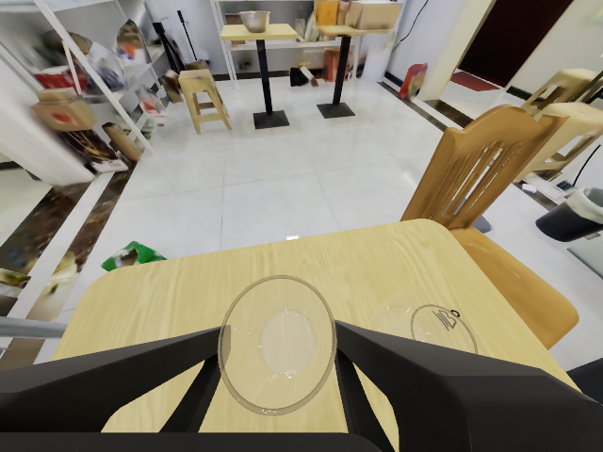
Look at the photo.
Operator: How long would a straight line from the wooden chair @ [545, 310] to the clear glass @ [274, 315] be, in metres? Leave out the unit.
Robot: 0.915
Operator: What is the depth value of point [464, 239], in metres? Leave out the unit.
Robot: 0.704
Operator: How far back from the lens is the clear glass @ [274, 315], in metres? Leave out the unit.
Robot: 0.146
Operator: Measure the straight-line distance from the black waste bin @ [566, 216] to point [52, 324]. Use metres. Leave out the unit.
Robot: 2.750
